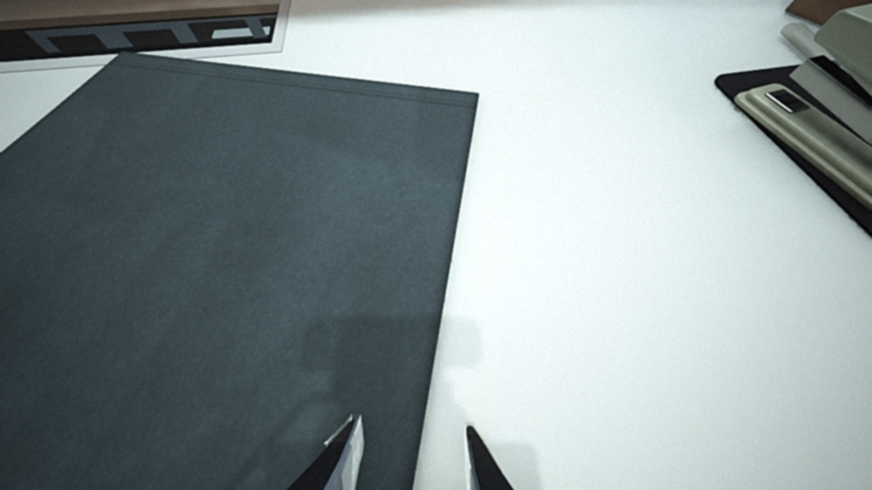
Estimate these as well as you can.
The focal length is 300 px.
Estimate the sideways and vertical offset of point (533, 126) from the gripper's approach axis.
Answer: Aligning the claw with point (533, 126) in the tool frame takes 7.9 cm right and 10.8 cm up.
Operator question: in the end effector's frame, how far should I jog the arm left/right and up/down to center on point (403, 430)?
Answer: To center point (403, 430) on the tool axis, the gripper moves 0.6 cm left and 2.6 cm down.
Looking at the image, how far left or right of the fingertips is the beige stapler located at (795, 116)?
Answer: With respect to the gripper tips, the lateral displacement of the beige stapler located at (795, 116) is 26.0 cm right.
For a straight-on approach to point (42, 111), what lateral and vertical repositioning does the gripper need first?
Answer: To point right at point (42, 111), I need to shift 29.0 cm left and 12.0 cm up.
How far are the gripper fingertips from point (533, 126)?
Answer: The distance from the fingertips to point (533, 126) is 21.0 cm.
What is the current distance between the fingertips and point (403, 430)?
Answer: From the end effector fingertips to point (403, 430) it is 3.6 cm.
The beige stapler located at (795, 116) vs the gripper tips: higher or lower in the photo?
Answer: The beige stapler located at (795, 116) is higher in the photo.
